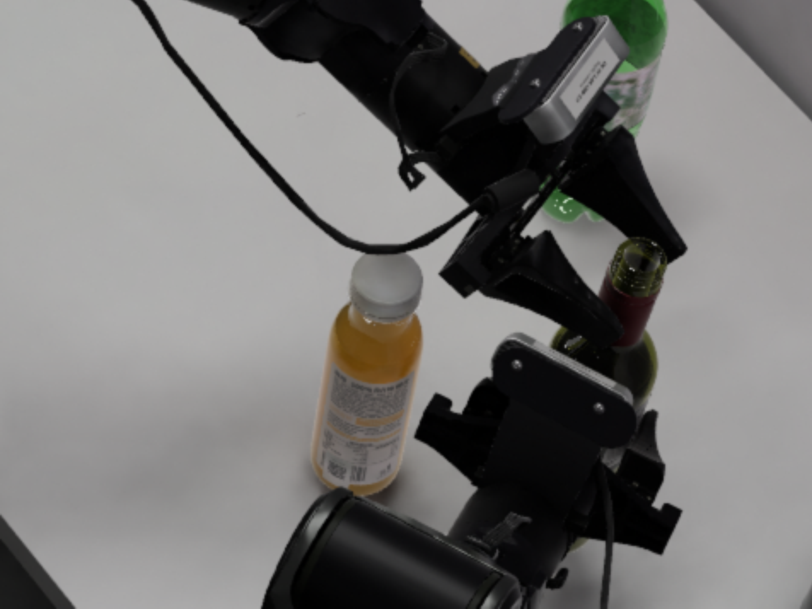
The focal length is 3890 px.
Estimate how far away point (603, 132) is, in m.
2.044
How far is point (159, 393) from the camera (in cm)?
223.9
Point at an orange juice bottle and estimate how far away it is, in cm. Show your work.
Location: (355, 408)
Opposite edges: (321, 383), (414, 399)
Apparent size = √((414 − 321)² + (399 − 383)²) = 94 px
Real size ≈ 5.2 cm
Distance = focal length × real size ÷ apparent size = 3890 × 5.2 ÷ 94 = 215.2 cm
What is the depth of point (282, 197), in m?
2.335
